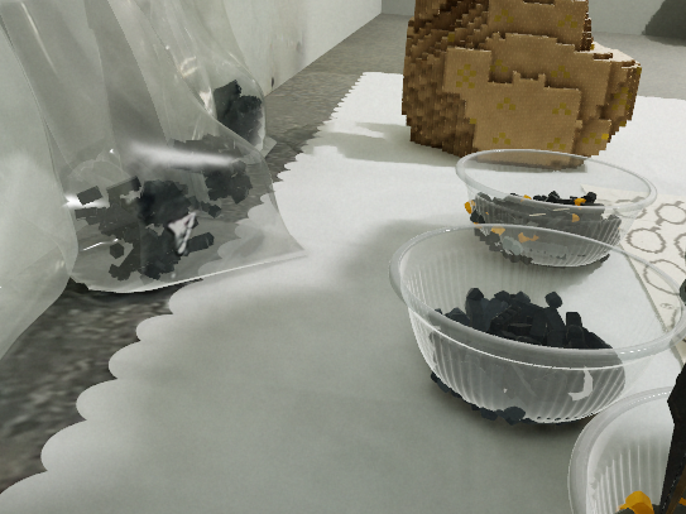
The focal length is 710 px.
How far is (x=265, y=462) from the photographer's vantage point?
30.3 cm

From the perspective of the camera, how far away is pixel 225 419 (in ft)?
1.076

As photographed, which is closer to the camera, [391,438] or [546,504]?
[546,504]

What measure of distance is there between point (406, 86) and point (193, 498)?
1.883ft

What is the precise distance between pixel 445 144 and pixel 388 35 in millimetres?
1150

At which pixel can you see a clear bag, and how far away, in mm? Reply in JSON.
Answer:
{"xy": [130, 217], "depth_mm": 408}

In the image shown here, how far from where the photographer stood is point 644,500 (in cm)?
24.7

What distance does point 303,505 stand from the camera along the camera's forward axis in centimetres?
28.1

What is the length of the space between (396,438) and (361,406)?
28mm

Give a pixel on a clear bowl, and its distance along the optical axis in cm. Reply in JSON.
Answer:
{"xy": [612, 311], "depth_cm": 38.3}

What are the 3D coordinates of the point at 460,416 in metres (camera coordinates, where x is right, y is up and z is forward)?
(0.056, -0.075, 0.337)

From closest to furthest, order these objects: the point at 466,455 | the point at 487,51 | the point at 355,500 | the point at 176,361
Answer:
1. the point at 355,500
2. the point at 466,455
3. the point at 176,361
4. the point at 487,51

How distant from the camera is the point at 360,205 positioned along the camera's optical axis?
60.3cm

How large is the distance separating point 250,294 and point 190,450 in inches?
5.74

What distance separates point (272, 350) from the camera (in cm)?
38.4

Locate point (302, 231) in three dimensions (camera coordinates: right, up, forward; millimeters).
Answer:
(-30, 20, 541)

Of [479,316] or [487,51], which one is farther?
[487,51]

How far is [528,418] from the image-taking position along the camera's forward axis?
1.058 feet

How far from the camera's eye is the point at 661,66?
1.620 m
